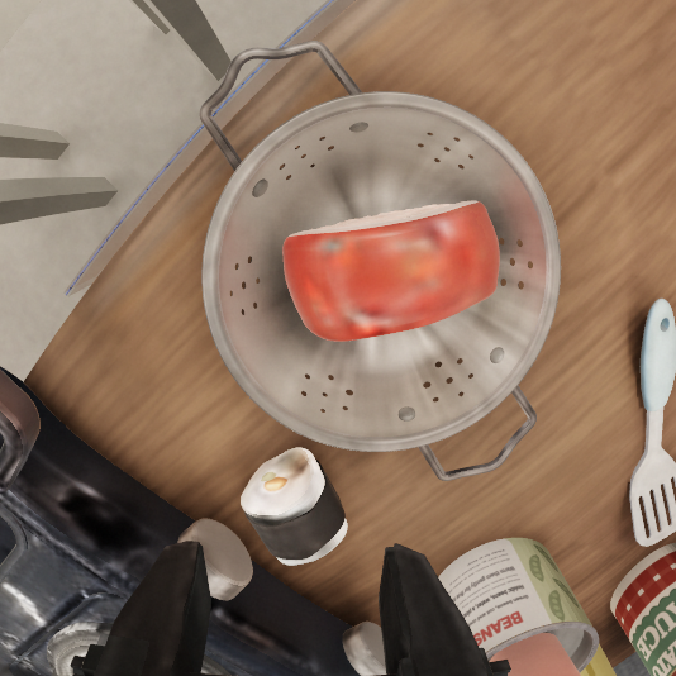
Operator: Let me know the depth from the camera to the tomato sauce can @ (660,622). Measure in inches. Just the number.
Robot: 7.2
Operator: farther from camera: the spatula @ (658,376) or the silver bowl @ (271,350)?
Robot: spatula
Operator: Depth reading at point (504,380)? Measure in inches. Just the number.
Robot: 5.3
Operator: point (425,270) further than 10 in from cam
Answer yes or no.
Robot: No
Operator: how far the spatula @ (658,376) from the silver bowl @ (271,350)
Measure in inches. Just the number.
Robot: 6.0
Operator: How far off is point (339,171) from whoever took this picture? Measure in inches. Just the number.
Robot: 5.3
